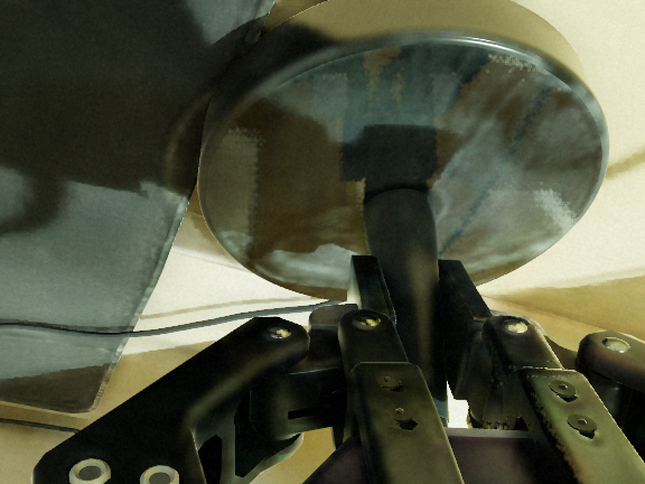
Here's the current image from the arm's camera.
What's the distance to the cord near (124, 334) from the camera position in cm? 26.2
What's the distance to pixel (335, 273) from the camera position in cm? 20.9
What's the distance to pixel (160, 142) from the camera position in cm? 18.9
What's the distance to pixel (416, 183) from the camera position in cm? 17.0
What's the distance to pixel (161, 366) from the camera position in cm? 31.5
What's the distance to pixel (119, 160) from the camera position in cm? 19.2
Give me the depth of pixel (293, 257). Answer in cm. 20.0
